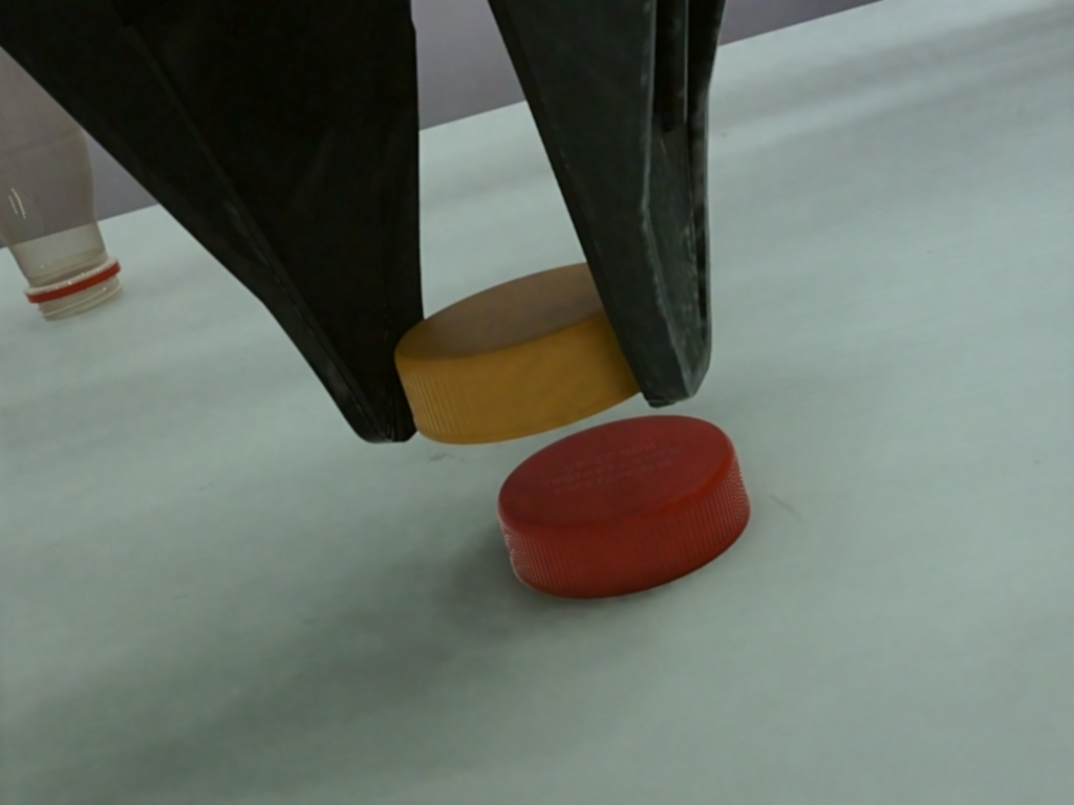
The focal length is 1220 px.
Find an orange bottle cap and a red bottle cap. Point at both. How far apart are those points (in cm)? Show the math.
Orange bottle cap: pixel (466, 373), depth ≈ 15.6 cm
Red bottle cap: pixel (656, 504), depth ≈ 17.9 cm
Gap in the image plane ≈ 3.3 cm
Depth gap = 17.9 - 15.6 = 2.3 cm
Total distance = sqrt(gap in the image plane^2 + depth gap^2) = sqrt(3.3^2 + 2.3^2) = 4.0 cm
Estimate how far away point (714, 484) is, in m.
0.18
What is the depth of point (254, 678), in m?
0.19
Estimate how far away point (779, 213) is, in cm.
35.0
